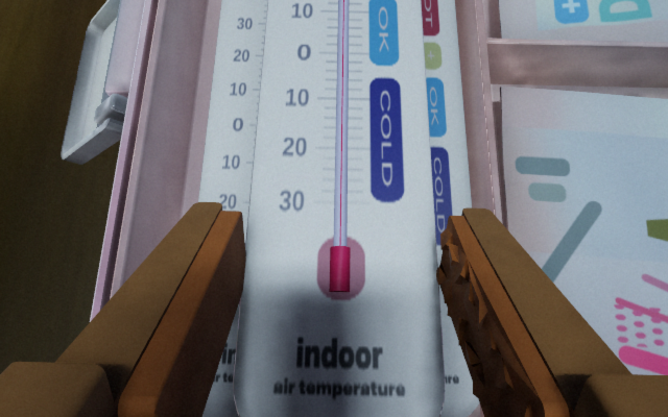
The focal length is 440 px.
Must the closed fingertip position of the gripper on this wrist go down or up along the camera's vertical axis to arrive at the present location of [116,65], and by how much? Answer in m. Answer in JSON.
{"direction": "up", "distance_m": 0.038}

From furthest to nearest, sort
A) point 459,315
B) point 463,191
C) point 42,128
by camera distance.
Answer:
point 42,128
point 463,191
point 459,315

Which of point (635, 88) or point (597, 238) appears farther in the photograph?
point (635, 88)

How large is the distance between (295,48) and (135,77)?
0.125ft

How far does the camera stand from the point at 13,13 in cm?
25.8

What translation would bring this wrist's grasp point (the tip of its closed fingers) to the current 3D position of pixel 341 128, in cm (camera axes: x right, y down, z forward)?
(0.0, -2.0, 0.8)

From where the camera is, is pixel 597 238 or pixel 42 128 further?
pixel 42 128

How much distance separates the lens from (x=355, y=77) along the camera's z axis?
0.081 metres

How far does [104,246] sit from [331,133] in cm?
4.9

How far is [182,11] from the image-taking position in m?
0.110

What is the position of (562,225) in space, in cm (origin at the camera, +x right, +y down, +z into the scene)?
(5.3, 0.4, 10.1)

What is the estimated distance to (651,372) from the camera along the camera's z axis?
0.300ft

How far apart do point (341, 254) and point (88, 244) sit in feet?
0.640

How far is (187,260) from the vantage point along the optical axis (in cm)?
5.2

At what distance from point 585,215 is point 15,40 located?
0.302 meters

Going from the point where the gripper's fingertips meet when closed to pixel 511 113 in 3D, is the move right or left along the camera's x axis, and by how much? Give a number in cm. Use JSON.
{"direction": "right", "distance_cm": 4.4}

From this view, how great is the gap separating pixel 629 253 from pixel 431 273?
0.196 ft

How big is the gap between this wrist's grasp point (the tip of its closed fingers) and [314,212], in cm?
0.8

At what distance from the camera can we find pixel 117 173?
0.290ft

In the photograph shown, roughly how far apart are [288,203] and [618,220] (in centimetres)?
7.8

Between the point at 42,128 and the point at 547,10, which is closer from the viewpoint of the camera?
the point at 547,10

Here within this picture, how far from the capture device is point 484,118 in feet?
0.326

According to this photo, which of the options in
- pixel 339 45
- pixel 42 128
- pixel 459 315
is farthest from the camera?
pixel 42 128

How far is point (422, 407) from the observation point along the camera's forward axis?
62mm

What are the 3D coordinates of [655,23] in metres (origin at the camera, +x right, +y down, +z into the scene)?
(0.081, -0.047, 0.111)

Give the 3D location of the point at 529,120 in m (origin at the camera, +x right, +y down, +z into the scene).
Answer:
(0.049, -0.022, 0.110)

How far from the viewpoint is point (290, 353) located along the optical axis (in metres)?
0.064
